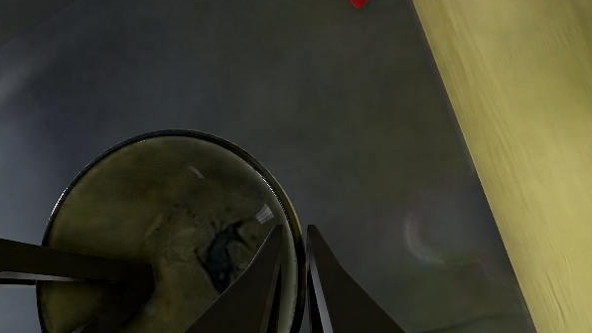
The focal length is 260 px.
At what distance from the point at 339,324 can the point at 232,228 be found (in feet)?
0.339

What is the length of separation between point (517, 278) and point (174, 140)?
0.354 m

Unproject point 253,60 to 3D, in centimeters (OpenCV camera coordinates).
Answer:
(-4.9, -12.3, 29.5)

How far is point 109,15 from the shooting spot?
0.327m

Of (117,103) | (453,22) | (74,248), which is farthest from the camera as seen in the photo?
(117,103)

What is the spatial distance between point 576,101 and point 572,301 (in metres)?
0.157

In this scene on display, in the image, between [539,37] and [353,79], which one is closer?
[539,37]

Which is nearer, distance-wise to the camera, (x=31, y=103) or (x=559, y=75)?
(x=559, y=75)

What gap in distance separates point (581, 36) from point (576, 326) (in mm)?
212

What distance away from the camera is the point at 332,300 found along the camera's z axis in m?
0.059

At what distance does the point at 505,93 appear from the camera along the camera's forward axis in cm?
17.3

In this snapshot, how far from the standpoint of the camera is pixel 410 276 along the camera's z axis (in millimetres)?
284

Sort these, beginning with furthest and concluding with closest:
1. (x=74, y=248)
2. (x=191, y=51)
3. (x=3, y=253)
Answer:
(x=191, y=51) → (x=74, y=248) → (x=3, y=253)

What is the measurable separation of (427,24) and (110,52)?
37.5 centimetres

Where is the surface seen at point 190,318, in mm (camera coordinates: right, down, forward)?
(-55, 80, 134)

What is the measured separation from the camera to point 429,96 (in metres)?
0.282

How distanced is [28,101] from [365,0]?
0.438 m

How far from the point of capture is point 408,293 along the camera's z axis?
28.1cm

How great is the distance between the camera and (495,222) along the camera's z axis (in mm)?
276

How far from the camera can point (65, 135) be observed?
339 millimetres

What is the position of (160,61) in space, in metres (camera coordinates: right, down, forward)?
(-0.170, -0.132, 0.320)

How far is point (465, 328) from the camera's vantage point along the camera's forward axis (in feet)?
0.911

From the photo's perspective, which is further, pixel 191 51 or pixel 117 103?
pixel 117 103
